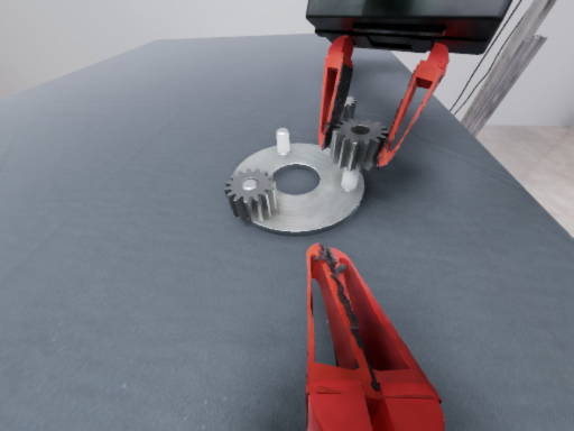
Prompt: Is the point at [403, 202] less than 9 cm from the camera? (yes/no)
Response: No

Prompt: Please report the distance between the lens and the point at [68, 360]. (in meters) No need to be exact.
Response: Roughly 0.12 m.

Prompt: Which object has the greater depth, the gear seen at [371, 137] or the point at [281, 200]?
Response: The point at [281, 200] is the more distant one.

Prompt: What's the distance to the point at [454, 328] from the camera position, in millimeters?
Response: Somewhere near 124 mm.

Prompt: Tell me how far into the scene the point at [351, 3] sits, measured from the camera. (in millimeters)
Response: Roughly 120 mm.

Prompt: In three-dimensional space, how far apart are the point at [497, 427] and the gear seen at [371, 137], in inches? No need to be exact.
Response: Roughly 7 in.

